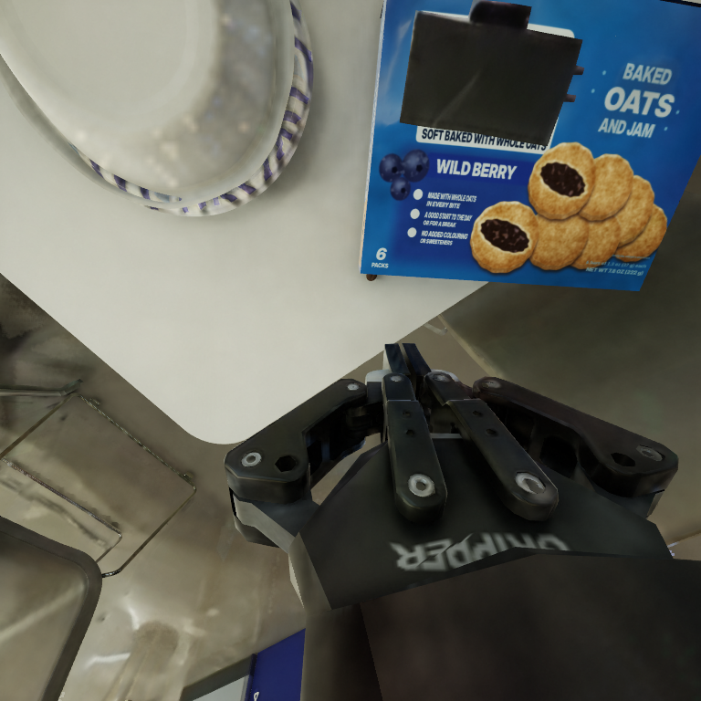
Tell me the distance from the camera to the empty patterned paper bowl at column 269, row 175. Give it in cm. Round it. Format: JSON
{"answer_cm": 18}
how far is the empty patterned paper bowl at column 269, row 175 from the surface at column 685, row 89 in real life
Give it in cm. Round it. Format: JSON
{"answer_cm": 24}
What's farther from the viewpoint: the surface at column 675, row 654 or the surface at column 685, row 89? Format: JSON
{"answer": "surface at column 685, row 89"}
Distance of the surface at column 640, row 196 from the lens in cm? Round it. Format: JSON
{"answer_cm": 19}
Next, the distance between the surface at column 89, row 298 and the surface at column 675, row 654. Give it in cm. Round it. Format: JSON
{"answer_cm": 32}
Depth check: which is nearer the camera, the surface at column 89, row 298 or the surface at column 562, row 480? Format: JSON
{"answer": "surface at column 562, row 480"}
